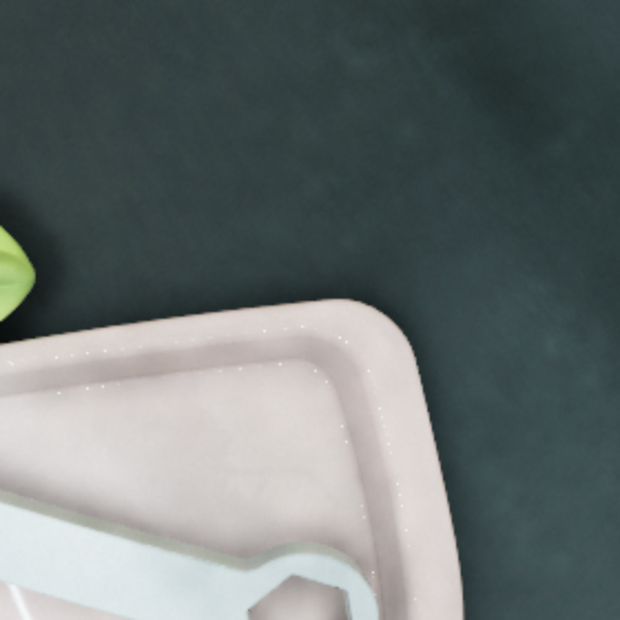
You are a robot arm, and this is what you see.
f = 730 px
What depth would a depth sensor at the camera report for the spot at pixel x=404, y=585?
=> 166 mm
Estimate the distance that separates the spot at pixel x=404, y=585 and the spot at pixel x=25, y=426.
=> 101 mm
How far from the camera would you say the spot at pixel x=25, y=426 is?
=> 170 mm
Looking at this photo, what's the depth of the spot at pixel x=25, y=348?
=> 162 mm
Report the depth value at the spot at pixel x=5, y=395.
=> 169 mm
What distance is there between the spot at pixel x=111, y=490 and the spot at pixel x=156, y=16?
=> 125 mm
how far away is the spot at pixel x=156, y=16 from the camera in this shot
=> 185 mm
